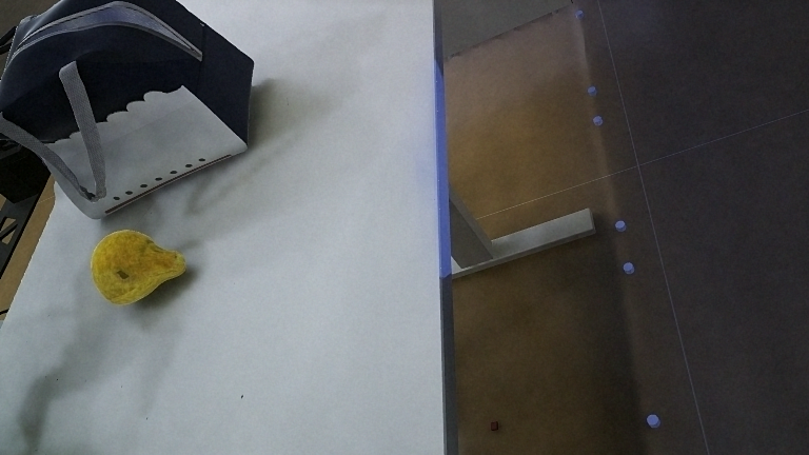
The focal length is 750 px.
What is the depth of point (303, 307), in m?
0.633
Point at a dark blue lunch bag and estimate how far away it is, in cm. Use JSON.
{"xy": [155, 70], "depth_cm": 74.6}
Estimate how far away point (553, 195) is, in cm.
162.7
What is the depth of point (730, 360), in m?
1.218
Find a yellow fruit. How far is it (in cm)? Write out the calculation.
Position in the image: (129, 280)
Endpoints: (95, 285), (157, 246)
Span in pixels = sqrt((157 - 95)^2 + (285 - 246)^2) = 73 px
Actual span: about 6.8 cm
Depth = focal length * actual span / span in pixels = 750 * 6.8 / 73 = 69.9 cm
